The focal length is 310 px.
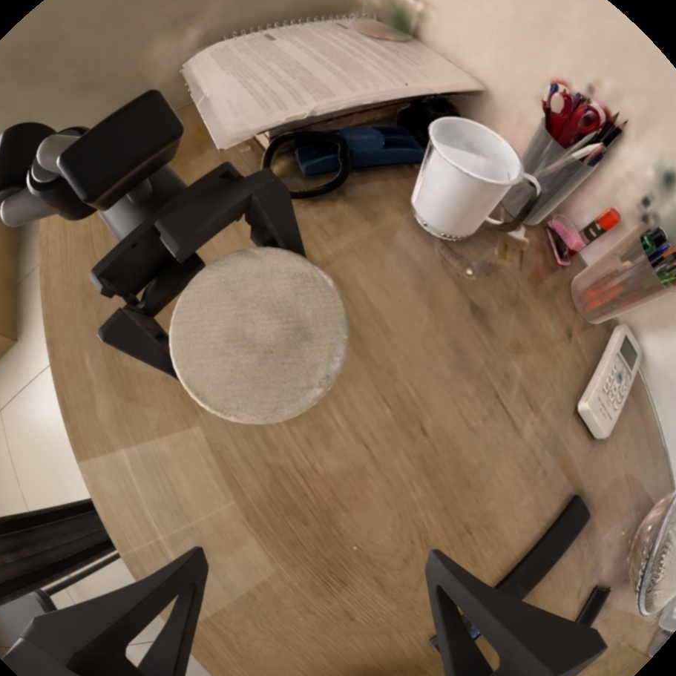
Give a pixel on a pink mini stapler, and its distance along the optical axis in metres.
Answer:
(568,237), 0.264 metres

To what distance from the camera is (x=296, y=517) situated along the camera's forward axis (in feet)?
0.69

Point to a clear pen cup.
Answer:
(600, 286)

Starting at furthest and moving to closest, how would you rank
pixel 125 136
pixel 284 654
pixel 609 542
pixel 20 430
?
pixel 20 430 > pixel 609 542 > pixel 284 654 > pixel 125 136

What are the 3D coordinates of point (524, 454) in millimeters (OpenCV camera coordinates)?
(171, 103, 231)

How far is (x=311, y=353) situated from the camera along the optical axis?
14.1cm

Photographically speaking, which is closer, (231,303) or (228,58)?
(231,303)

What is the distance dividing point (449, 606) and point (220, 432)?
0.20m

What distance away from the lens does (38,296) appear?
39.96 inches

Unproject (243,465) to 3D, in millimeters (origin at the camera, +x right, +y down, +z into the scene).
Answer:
(-73, 99, 219)

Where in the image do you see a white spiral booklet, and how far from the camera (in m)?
(231, 76), 0.233 m

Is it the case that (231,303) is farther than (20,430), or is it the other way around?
(20,430)

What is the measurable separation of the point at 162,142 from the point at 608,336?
43.2 cm

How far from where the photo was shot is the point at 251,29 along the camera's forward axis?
25.8 centimetres

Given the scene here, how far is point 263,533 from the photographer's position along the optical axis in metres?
0.20

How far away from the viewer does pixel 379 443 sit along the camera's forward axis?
0.754 feet

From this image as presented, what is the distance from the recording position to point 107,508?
7.67 inches

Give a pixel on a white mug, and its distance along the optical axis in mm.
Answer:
[478,160], 246 mm

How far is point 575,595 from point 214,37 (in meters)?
0.84

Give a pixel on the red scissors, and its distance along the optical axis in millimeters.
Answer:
[573, 133], 193 millimeters

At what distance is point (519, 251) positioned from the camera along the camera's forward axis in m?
0.29

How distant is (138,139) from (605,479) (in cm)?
44.5
